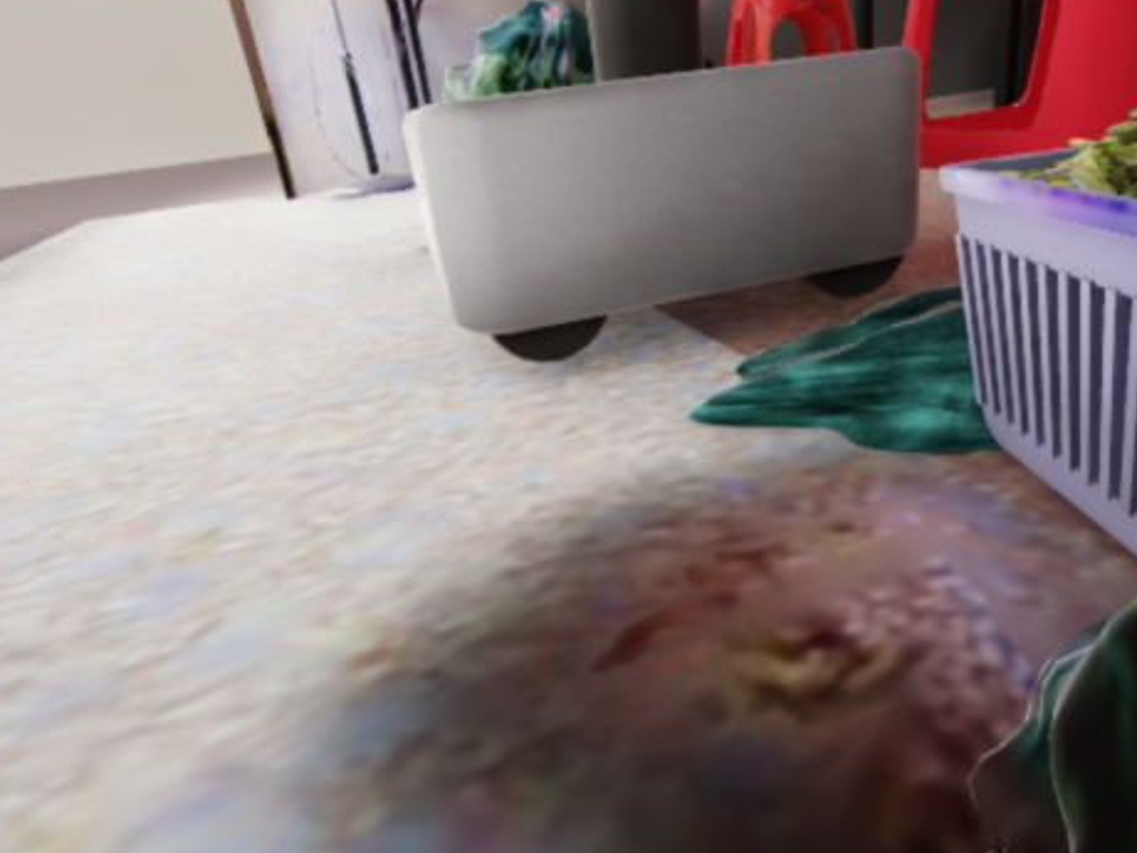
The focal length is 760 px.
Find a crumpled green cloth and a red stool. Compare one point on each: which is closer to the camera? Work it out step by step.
Crumpled green cloth: pixel (905, 404), depth ~ 56.4 cm
Red stool: pixel (760, 13), depth ~ 208.0 cm
Comparison: 56.4 < 208.0
Answer: crumpled green cloth
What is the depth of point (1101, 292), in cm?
37.3
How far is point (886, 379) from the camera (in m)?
0.58
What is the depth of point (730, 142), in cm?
70.9
